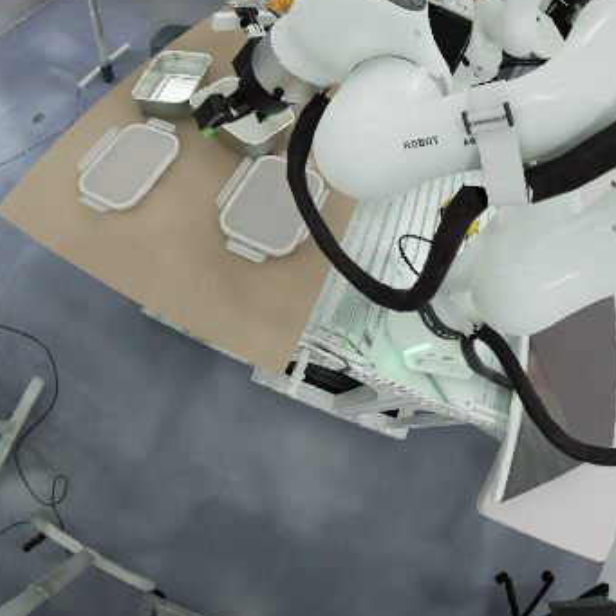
I'm wondering how far the translucent plastic lid at (130,176) is from the spot at pixel (526,156). Reply in plain English. Answer: Going straight from the spot at pixel (526,156) to the translucent plastic lid at (130,176) covers 59.3cm.
Quick one: depth of the translucent plastic lid at (130,176)? Reply in plain English. Answer: From the viewpoint of this photo, the translucent plastic lid at (130,176) is 54.8cm away.
Depth of the spot at pixel (595,347) from the viewer? Reply in plain English. Answer: The distance from the camera to the spot at pixel (595,347) is 74.5cm.
What's the as-the-crow-flies distance from the spot at pixel (244,134) to the spot at pixel (562,483)? Reply in plain English. Answer: In the real scene, the spot at pixel (244,134) and the spot at pixel (562,483) are separated by 108.2cm, point to point.
What's the camera's distance to the spot at pixel (111,242)? Reply in plain English. Answer: By my estimate, the spot at pixel (111,242) is 51.3cm from the camera.
How far is the spot at pixel (562,483) from where the picture was taken? Reply in plain English. Answer: The spot at pixel (562,483) appears at a camera distance of 67.2cm.
